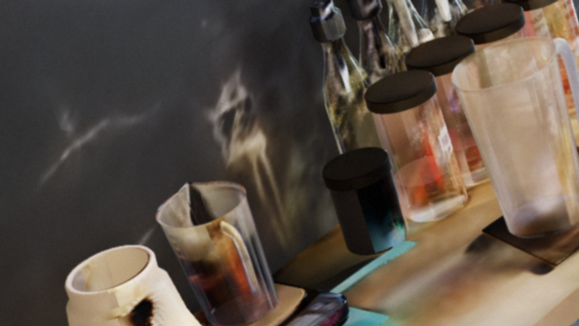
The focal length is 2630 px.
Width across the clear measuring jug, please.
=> 0.10 m
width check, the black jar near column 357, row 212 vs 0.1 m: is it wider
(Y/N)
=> N
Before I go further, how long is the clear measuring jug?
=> 0.20 m
